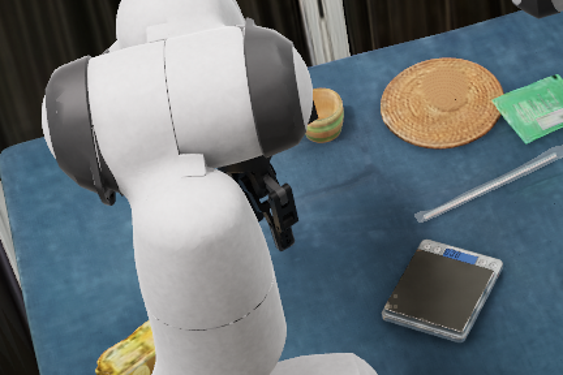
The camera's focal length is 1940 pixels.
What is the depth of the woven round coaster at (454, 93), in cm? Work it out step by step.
Real size ≈ 14.5 cm
Edges: (380, 104), (494, 104)
Apparent size = 494 - 380 = 114 px
Depth = focal length · real size / apparent size = 1940 · 14.5 / 114 = 246.8 cm
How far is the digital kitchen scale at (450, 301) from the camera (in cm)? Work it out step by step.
Real size ≈ 10.2 cm
Edges: (405, 270), (480, 310)
Apparent size = √((480 - 405)² + (310 - 270)²) = 85 px
Depth = focal length · real size / apparent size = 1940 · 10.2 / 85 = 232.8 cm
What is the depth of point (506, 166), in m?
2.37
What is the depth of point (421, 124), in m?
2.42
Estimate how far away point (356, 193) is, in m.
2.37
